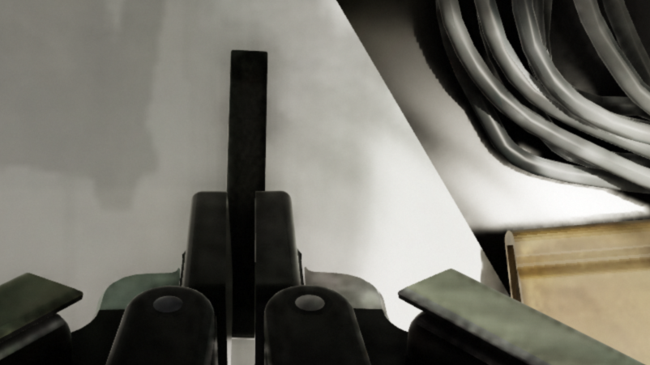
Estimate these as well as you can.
- How far does the TCP still need to travel forward to reach the level of the grey cable coil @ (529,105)? Answer in a sentence.
- Only counting the approach direction, the grey cable coil is forward of the fingertip plane by 8.1 cm.
- How much lateral travel brings the tool tip in line with the grey cable coil? Answer in a sentence.
- Taken left-right from the claw, the grey cable coil is located 7.9 cm to the right.
